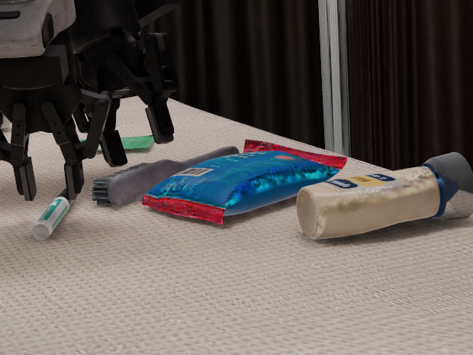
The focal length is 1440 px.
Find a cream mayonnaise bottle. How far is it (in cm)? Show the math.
Location: (349, 196)
Opposite edges: (297, 215), (442, 190)
Size in pixels = √((442 − 297)² + (215 − 190)²) = 147 px
Physical size ≈ 12.4 cm
Depth = focal length × physical size ÷ size in pixels = 1440 × 12.4 ÷ 147 = 121.5 cm
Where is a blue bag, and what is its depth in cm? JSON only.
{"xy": [217, 185], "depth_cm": 131.2}
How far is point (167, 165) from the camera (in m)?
1.452
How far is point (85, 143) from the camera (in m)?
1.324
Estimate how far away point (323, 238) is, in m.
1.217
